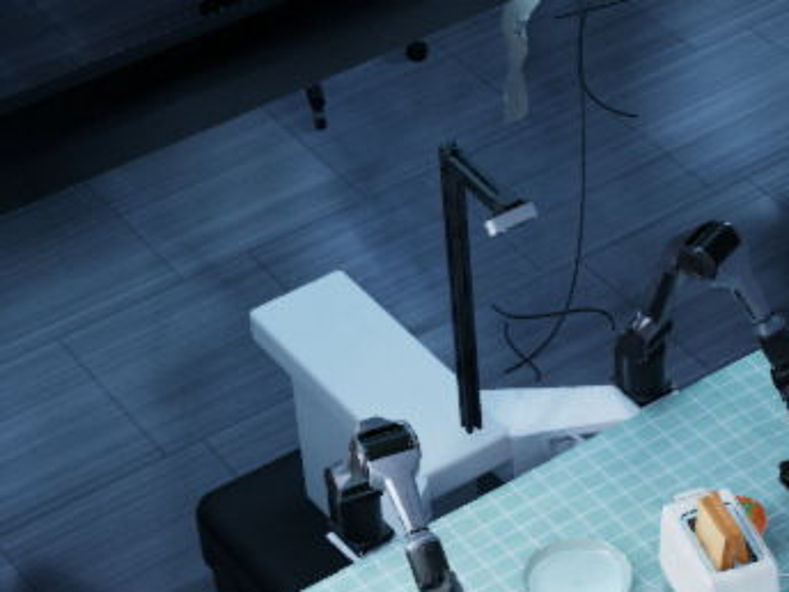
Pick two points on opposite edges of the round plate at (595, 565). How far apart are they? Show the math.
Real size ≈ 18.2 cm
Edge pixels: (521, 578), (632, 578)
Apparent size = 632 - 521 = 111 px
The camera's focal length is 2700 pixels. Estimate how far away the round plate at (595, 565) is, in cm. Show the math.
Depth = focal length × real size / apparent size = 2700 × 18.2 / 111 = 442.7 cm
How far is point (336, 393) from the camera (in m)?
4.921
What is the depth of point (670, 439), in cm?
467.6
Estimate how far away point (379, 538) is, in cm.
449.8
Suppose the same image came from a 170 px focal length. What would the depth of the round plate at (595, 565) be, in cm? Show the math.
Depth = focal length × real size / apparent size = 170 × 18.2 / 111 = 27.9 cm
